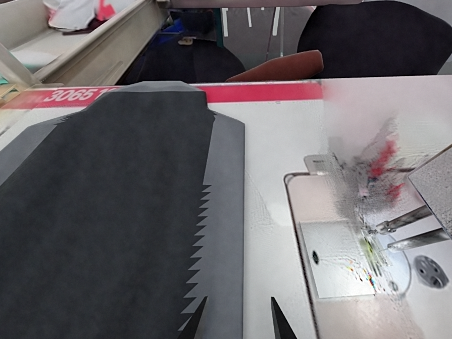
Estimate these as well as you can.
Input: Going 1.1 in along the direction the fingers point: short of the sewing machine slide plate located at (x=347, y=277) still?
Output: yes
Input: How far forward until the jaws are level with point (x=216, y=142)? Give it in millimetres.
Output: approximately 148 mm
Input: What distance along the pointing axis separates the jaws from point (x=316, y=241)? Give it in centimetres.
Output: approximately 6.7 cm
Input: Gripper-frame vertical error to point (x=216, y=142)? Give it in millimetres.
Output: up by 98 mm
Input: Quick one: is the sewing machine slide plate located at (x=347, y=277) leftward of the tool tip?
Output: no
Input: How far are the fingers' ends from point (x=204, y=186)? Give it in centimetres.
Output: approximately 11.9 cm
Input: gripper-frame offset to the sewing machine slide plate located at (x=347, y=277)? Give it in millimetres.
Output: right by 94 mm; down by 27 mm; forward by 48 mm
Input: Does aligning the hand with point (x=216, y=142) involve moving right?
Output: no
